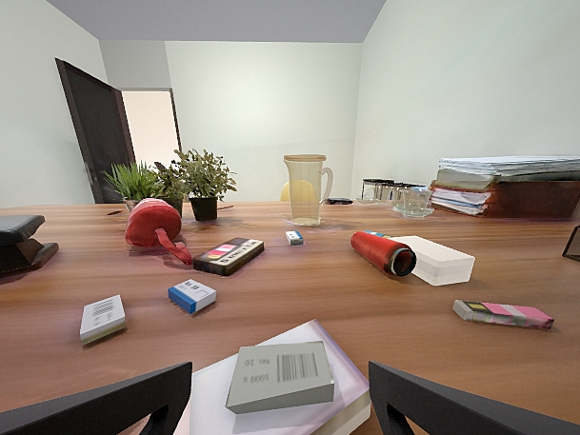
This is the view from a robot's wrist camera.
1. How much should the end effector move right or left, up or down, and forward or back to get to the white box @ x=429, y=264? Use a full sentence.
The fingertips will meet the white box @ x=429, y=264 after a gripper-frame move of 193 millimeters right, 31 millimeters up and 167 millimeters forward.
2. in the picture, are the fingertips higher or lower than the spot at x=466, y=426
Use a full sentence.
In the picture, the fingertips appear higher than the spot at x=466, y=426.
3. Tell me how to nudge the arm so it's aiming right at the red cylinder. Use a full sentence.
In the plane normal to the approach direction, the tool must move to align with the red cylinder by 143 millimeters right and 34 millimeters up.
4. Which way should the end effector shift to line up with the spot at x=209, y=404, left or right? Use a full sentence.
With the gripper as reference, the spot at x=209, y=404 sits to the left.
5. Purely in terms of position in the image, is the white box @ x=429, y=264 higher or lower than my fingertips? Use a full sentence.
The white box @ x=429, y=264 is higher in the image.
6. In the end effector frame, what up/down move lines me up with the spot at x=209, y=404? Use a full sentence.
In the wrist view, the vertical jog that puts the tool tip in line with the spot at x=209, y=404 is 30 millimeters down.
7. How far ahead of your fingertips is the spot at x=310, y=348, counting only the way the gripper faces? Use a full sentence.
The approach-axis offset between the TCP and the spot at x=310, y=348 is 40 millimeters.
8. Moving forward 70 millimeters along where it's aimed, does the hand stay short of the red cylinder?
yep
